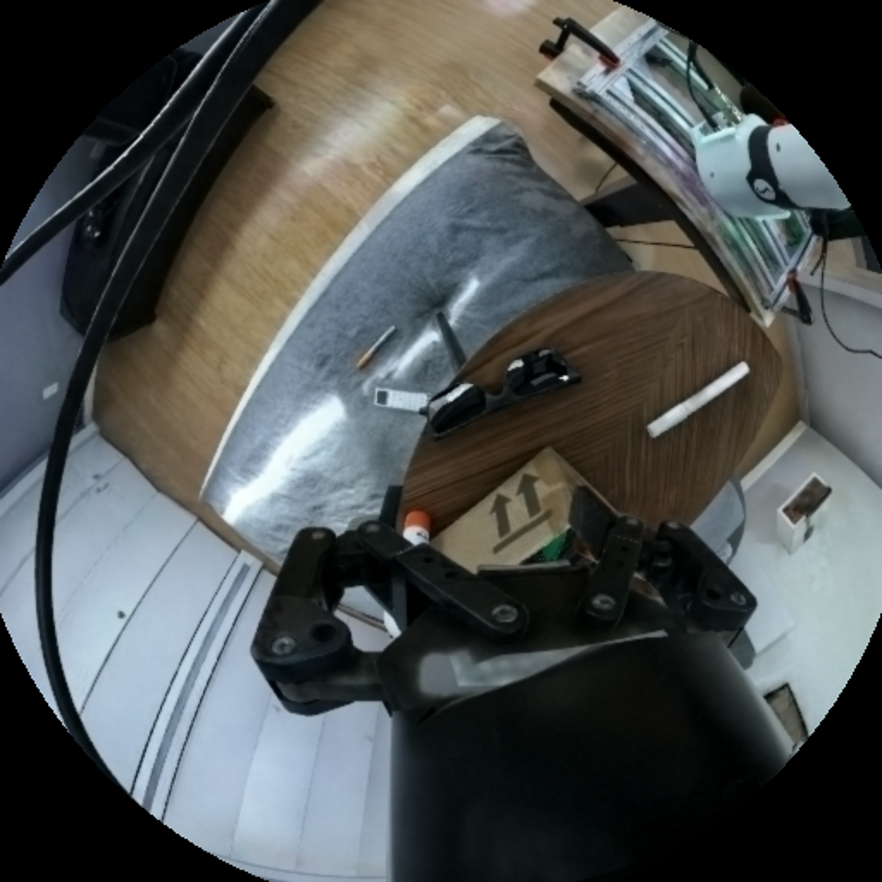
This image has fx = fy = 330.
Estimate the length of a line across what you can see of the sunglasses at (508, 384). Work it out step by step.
True span ≈ 12.8 cm
Edges: (427, 418), (567, 361)
Apparent span = √((567 - 427)² + (418 - 361)²) = 151 px
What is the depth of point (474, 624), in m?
0.066
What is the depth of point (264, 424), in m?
0.879
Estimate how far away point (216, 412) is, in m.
1.376
